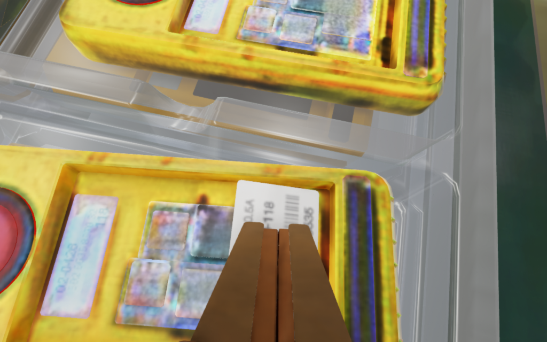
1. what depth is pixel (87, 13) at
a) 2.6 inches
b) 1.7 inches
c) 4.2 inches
c
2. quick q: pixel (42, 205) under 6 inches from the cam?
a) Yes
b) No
a
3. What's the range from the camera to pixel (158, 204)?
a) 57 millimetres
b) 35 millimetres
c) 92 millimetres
c
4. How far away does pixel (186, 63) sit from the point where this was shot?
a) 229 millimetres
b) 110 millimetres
b
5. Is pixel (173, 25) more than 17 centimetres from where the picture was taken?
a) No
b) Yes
a
